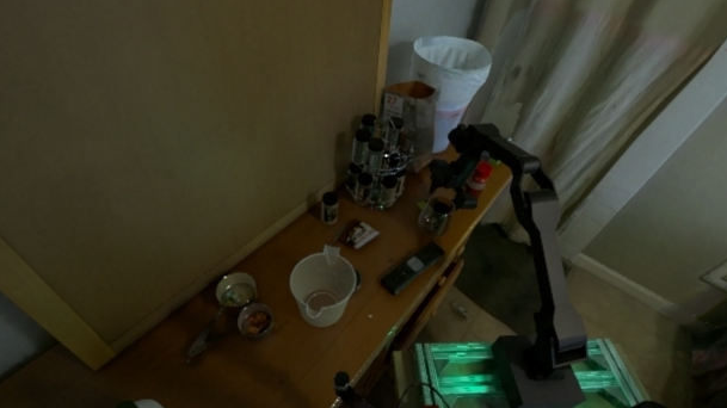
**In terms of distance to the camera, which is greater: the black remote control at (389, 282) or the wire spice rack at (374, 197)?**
the wire spice rack

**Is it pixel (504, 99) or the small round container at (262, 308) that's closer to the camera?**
the small round container at (262, 308)

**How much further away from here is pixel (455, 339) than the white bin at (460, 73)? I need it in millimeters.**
roughly 736 millimeters

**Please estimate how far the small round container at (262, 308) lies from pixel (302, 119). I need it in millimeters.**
roughly 434 millimeters

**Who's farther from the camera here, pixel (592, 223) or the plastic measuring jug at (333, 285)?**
pixel (592, 223)

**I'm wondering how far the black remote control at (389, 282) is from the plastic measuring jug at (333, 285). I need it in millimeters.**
roughly 134 millimeters

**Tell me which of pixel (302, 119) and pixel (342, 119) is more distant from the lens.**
pixel (342, 119)

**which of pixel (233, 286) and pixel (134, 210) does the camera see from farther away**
pixel (233, 286)

